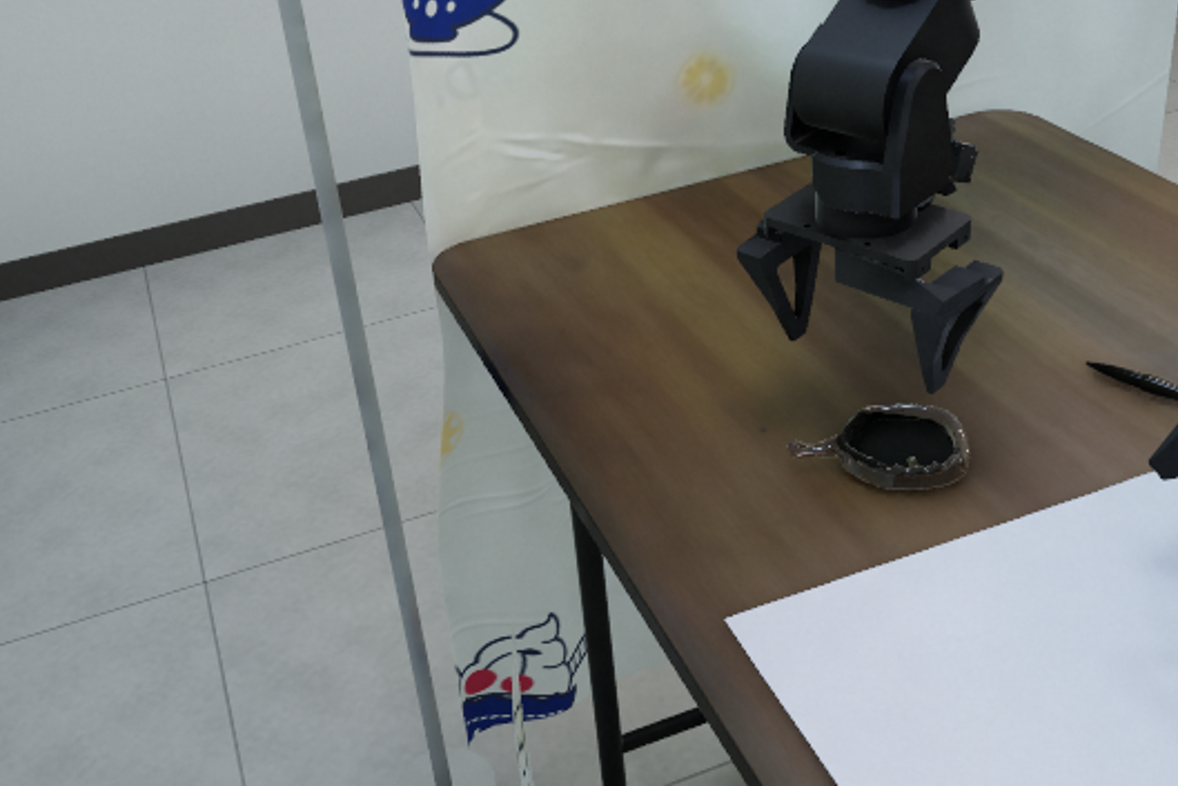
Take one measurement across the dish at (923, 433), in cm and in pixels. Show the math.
Physical size ≈ 10.7 cm
Edges: (786, 446), (968, 446)
Apparent size = 968 - 786 = 182 px
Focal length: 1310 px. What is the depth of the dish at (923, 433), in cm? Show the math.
Depth = focal length * physical size / apparent size = 1310 * 10.7 / 182 = 77.0 cm
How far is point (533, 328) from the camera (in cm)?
99.9
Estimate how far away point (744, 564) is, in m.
0.746
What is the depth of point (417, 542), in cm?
193.1
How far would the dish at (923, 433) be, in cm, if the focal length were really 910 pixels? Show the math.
Depth = focal length * physical size / apparent size = 910 * 10.7 / 182 = 53.5 cm
